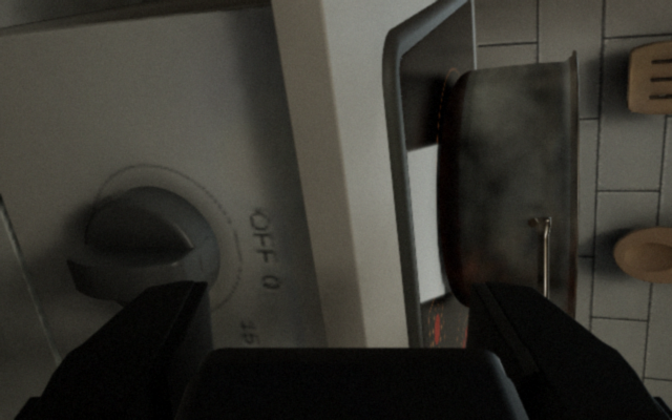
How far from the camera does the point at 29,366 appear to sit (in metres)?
0.237

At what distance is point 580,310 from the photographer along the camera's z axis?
0.439 metres

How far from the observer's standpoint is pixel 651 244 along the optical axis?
383 millimetres

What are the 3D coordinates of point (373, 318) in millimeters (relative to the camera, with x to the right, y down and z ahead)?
(11, 31, 171)

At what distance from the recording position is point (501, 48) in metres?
0.383

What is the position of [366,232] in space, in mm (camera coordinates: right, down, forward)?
(8, 6, 165)

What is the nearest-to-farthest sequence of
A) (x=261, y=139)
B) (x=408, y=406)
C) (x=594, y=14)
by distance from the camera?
(x=408, y=406), (x=261, y=139), (x=594, y=14)

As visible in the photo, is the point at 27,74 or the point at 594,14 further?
the point at 594,14

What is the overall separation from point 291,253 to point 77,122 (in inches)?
2.96

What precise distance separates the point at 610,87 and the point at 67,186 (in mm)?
320

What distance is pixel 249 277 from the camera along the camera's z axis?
0.183m

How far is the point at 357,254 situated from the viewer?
15.7 centimetres

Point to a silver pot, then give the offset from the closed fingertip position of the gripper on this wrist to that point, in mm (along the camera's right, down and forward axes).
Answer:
[527,170], offset (70, -39, 100)

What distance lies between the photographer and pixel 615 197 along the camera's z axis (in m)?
0.398

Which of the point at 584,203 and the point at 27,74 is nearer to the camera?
the point at 27,74

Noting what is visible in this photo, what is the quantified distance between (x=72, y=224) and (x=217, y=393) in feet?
0.553

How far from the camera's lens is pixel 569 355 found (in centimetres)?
9.1

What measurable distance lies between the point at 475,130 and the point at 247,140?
0.107 metres
